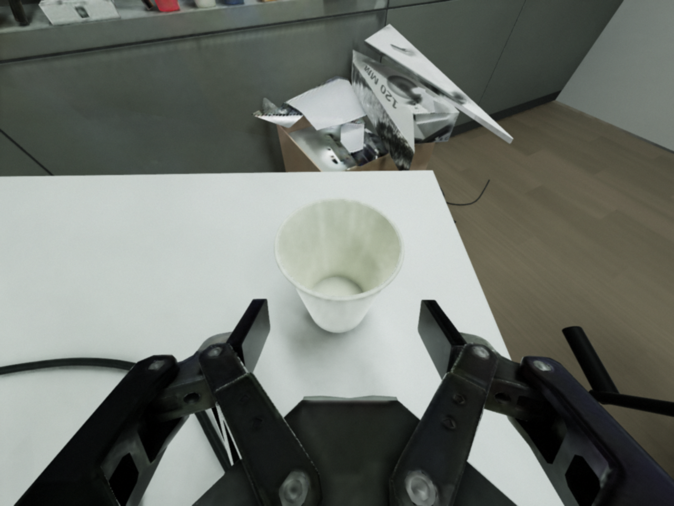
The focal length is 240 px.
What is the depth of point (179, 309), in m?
0.251
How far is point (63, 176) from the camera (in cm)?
37.4
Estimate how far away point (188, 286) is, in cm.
26.6
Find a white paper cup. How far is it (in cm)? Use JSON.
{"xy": [314, 244], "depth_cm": 21.9}
